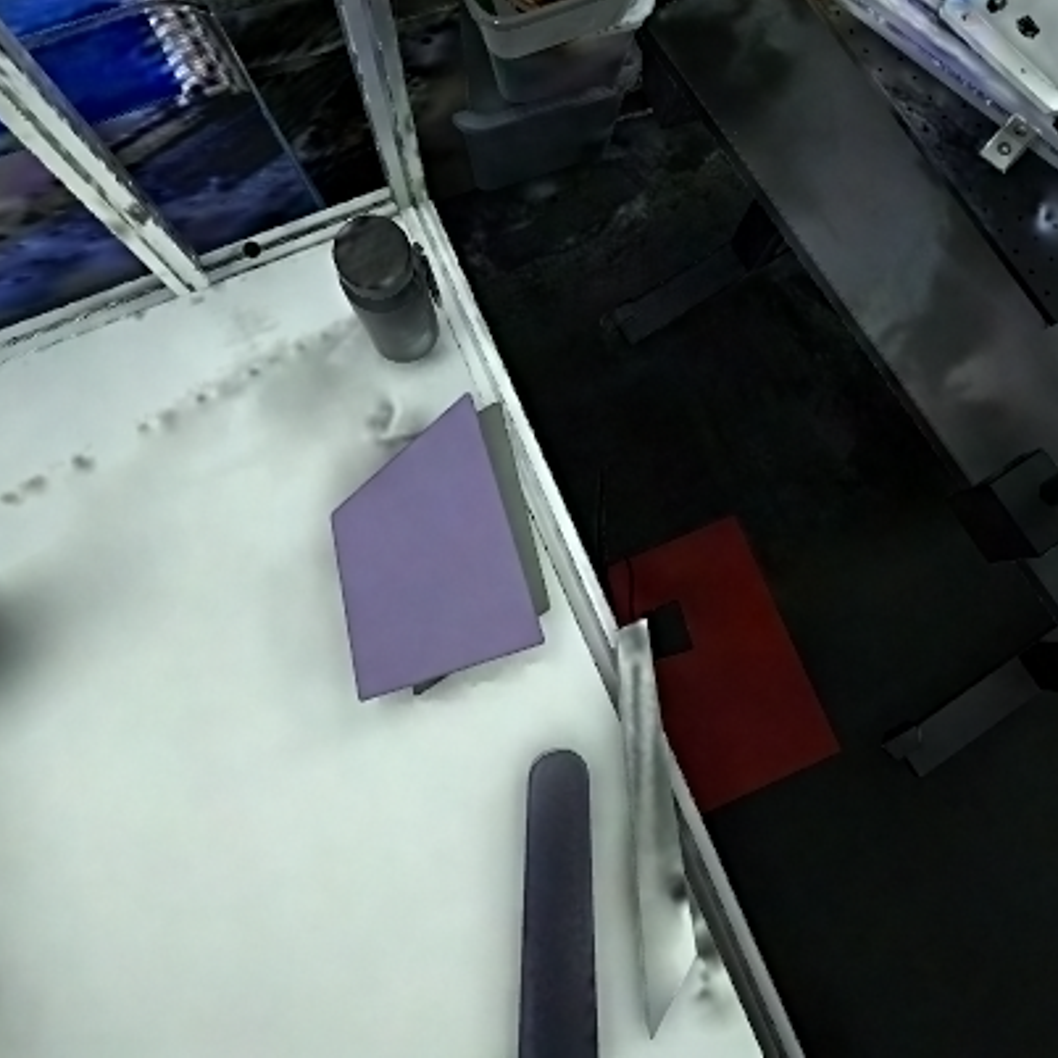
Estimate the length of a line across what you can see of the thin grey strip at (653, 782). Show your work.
Real span ≈ 35.3 cm
Opposite edges: (640, 618), (671, 999)
Span in pixels = √((671 - 640)² + (999 - 618)²) = 382 px
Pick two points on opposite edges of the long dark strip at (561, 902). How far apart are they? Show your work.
Real span ≈ 6.4 cm
Opposite edges: (524, 902), (592, 902)
Span in pixels = 592 - 524 = 68 px
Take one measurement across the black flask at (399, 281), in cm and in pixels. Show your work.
Real span ≈ 8.2 cm
Opposite edges: (352, 305), (431, 266)
Span in pixels = √((431 - 352)² + (305 - 266)²) = 88 px
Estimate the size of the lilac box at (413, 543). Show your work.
Real span ≈ 21.4 cm
Opposite edges: (389, 461), (453, 673)
Span in pixels = √((453 - 389)² + (673 - 461)²) = 221 px
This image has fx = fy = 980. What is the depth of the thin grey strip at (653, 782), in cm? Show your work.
Distance = focal length × real span / span in pixels = 980 × 35.3 / 382 = 90.6 cm
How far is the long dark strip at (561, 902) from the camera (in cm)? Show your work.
Distance = focal length × real span / span in pixels = 980 × 6.4 / 68 = 92.2 cm
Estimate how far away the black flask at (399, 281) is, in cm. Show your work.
Distance = focal length × real span / span in pixels = 980 × 8.2 / 88 = 91.3 cm
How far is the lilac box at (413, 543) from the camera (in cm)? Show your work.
Distance = focal length × real span / span in pixels = 980 × 21.4 / 221 = 94.9 cm
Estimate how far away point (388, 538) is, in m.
0.952
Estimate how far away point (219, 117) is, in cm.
89.2
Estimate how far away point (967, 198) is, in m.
0.970
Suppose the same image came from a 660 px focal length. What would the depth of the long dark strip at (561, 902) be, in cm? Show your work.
Distance = focal length × real span / span in pixels = 660 × 6.4 / 68 = 62.1 cm
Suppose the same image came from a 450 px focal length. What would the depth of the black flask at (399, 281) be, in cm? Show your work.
Distance = focal length × real span / span in pixels = 450 × 8.2 / 88 = 41.9 cm
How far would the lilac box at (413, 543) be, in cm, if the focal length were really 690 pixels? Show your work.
Distance = focal length × real span / span in pixels = 690 × 21.4 / 221 = 66.8 cm
